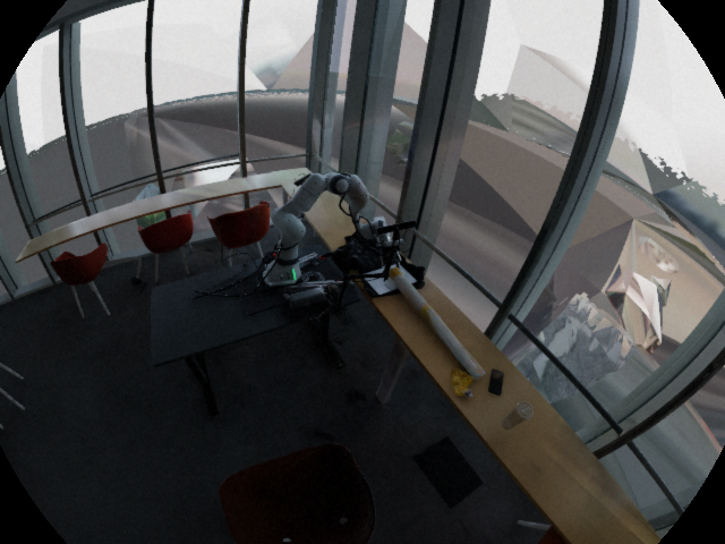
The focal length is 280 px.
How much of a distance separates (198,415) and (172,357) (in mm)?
751

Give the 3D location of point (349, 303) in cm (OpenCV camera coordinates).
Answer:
(-7.4, 17.6, 155.4)

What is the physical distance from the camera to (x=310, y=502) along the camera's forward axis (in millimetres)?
962

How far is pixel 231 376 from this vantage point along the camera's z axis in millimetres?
1814

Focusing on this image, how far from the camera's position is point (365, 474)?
140.8 centimetres

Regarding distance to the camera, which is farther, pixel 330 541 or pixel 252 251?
pixel 252 251

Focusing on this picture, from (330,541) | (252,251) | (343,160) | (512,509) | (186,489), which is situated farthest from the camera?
(252,251)

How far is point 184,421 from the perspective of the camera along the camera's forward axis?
1.45m

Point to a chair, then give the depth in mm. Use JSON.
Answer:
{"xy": [181, 228], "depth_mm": 2157}

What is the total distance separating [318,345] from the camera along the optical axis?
216.7 cm

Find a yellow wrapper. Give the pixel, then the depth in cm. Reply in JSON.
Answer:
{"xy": [461, 389], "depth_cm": 116.4}

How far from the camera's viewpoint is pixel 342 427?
1.65 m

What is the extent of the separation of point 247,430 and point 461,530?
1545 millimetres

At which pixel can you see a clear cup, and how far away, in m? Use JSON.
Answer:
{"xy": [518, 414], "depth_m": 0.916}

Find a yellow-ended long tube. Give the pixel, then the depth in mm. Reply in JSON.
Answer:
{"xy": [478, 370], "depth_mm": 1205}

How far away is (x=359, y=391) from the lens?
188.5 cm

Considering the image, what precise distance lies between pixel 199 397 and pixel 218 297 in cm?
85.6

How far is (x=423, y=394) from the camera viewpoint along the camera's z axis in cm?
190.5

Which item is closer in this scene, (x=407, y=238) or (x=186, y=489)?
(x=186, y=489)

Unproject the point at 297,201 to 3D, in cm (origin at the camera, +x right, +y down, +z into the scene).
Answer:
(-32.1, -34.9, 130.9)

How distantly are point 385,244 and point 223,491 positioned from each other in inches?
60.08
